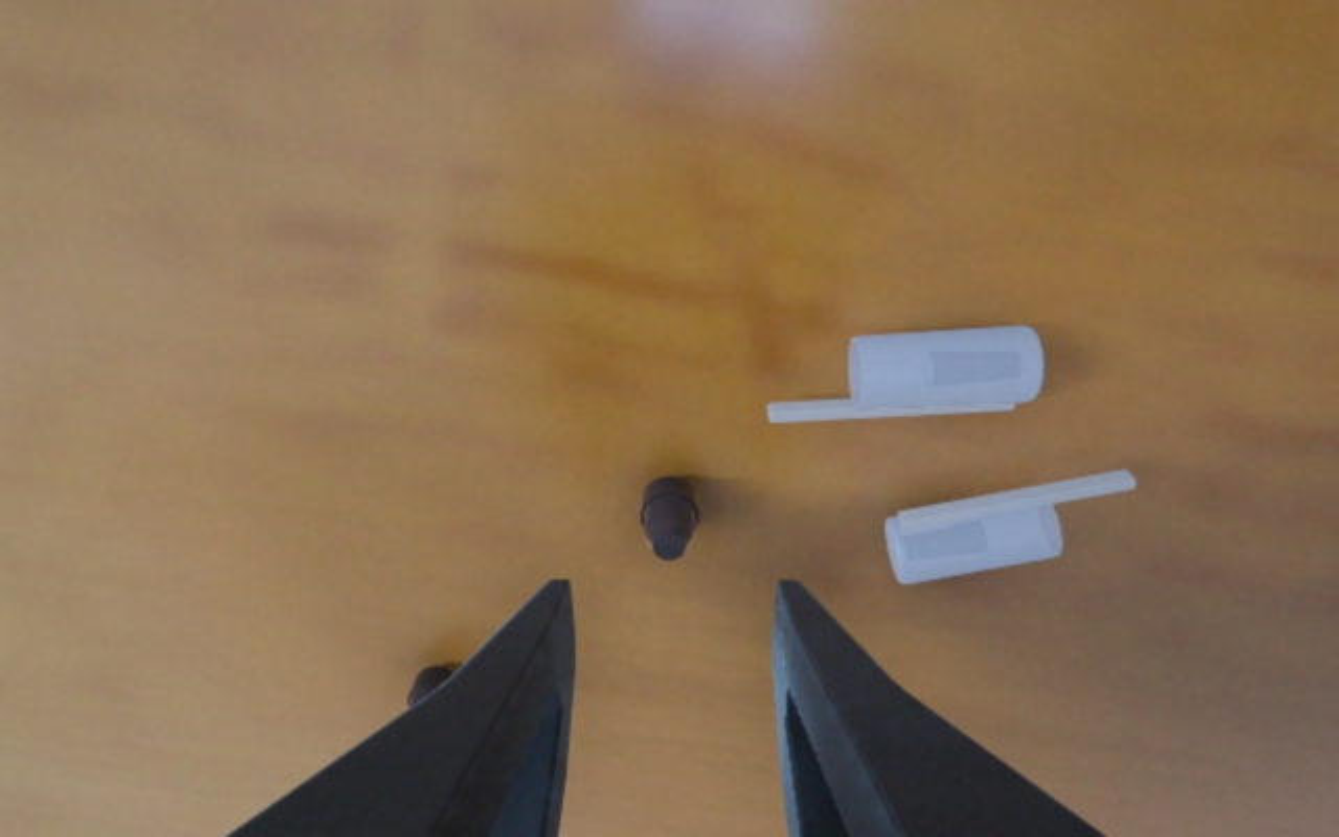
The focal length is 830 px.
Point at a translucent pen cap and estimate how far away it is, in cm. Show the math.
Pixel: (927, 369)
Edges: (903, 332), (907, 416)
Size in pixels = √((907 - 903)² + (416 - 332)²) = 84 px
True size ≈ 1.2 cm
Distance = focal length · true size / size in pixels = 830 · 1.2 / 84 = 11.9 cm
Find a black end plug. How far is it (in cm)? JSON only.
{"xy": [670, 511], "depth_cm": 12.1}
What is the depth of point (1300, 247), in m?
0.111
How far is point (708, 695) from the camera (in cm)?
15.3
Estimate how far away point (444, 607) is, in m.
0.144
